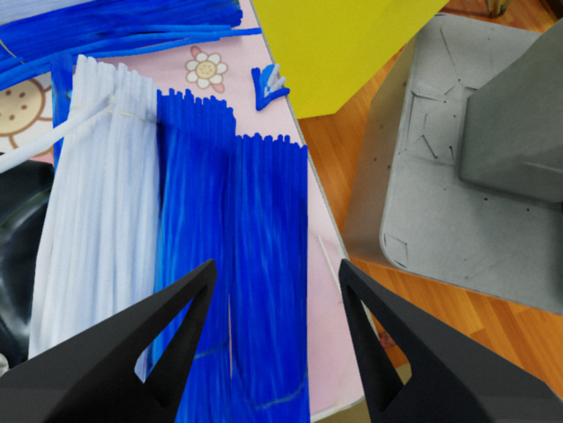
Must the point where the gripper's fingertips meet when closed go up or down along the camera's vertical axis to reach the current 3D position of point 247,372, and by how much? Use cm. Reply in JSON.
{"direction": "down", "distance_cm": 8.6}

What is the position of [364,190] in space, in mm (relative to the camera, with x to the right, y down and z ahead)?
(180, -45, 395)

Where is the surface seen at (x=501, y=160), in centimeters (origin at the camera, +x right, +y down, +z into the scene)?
(29.2, -6.8, 24.3)

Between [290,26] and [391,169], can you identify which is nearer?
[391,169]

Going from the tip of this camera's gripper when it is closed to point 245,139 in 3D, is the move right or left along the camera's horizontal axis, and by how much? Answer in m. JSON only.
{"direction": "left", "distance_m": 0.031}

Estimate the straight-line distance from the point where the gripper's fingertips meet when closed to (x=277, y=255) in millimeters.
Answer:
36

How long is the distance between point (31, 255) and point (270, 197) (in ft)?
0.695

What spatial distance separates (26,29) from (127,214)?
24.3 cm

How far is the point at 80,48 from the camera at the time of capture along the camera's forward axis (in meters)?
0.202

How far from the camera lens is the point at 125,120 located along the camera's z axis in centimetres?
14.8

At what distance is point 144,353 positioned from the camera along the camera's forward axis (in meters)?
0.129

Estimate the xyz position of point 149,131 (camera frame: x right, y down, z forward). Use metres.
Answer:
(-0.113, -0.068, 0.156)

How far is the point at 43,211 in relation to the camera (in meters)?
0.172

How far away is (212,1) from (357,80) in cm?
32.3

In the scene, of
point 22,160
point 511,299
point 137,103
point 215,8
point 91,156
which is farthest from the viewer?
point 511,299

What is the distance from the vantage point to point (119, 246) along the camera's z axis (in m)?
0.127

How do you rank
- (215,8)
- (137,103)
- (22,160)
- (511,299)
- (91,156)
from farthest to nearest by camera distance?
1. (511,299)
2. (215,8)
3. (137,103)
4. (91,156)
5. (22,160)

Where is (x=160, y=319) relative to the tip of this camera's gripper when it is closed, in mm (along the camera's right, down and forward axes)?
(-41, 5, -49)

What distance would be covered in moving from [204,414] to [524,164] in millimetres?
425

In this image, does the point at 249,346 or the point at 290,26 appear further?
the point at 290,26

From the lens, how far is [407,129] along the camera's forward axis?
314mm

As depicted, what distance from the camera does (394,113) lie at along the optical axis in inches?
13.85

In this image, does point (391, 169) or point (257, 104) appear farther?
point (391, 169)

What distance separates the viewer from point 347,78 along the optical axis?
0.389 metres

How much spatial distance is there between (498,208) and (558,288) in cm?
13.8

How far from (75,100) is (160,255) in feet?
0.442

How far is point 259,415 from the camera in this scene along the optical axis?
131 millimetres
